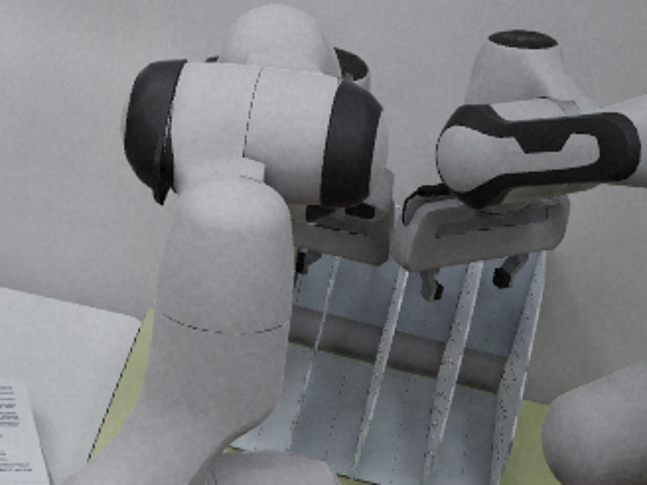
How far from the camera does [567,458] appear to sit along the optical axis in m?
2.053

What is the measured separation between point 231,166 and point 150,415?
0.210 m

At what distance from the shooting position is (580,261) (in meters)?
2.765

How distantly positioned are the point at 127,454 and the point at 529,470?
3.354ft

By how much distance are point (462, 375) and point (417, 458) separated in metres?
0.198

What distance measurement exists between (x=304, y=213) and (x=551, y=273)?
65.1 cm

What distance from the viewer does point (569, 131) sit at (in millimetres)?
2035

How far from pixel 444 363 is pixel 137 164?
1.043 meters

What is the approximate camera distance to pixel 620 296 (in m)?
2.781

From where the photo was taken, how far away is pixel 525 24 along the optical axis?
2.622 m

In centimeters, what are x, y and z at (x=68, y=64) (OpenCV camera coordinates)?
(-31.1, -21.8, 272.9)

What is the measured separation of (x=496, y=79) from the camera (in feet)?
7.286

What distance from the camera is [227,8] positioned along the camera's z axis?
266.2 centimetres

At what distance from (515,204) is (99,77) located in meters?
0.666

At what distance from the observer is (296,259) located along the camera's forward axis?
242.1 centimetres

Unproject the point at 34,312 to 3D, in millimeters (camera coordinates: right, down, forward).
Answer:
(-368, 89, 2848)

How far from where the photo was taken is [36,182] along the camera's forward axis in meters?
2.817

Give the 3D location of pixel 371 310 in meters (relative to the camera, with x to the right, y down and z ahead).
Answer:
(0.060, 0.085, 2.816)
